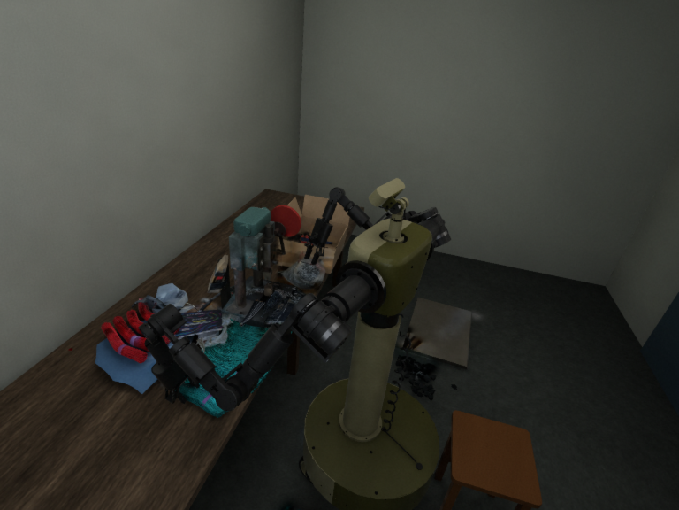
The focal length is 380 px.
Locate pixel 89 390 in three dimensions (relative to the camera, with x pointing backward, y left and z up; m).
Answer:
(-1.302, 0.845, -0.456)

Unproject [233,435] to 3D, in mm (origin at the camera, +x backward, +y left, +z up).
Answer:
(-1967, 540, -920)

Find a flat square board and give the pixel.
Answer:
[450,329]

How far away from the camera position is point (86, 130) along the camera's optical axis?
1442 mm

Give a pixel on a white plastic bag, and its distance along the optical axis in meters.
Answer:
[202,340], 1.468 meters

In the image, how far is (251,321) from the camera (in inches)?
62.76

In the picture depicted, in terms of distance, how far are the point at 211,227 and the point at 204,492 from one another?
4.784 feet

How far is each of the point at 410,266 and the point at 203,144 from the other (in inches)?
61.84

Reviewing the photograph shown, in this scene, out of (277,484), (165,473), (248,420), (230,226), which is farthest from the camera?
(230,226)

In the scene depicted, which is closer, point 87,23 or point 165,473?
point 165,473

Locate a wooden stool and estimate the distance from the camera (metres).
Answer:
(501, 471), 1.453 metres

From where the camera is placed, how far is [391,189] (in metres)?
1.165

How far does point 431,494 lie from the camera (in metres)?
1.800

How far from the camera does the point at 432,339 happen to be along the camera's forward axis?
104.66 inches

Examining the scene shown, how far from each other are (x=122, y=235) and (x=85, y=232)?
0.201m

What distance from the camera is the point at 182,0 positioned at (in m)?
1.788

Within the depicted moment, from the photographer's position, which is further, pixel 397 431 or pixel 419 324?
pixel 419 324

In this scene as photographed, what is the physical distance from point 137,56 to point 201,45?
0.477 metres

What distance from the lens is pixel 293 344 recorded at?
221.7cm

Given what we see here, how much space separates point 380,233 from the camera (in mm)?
1262
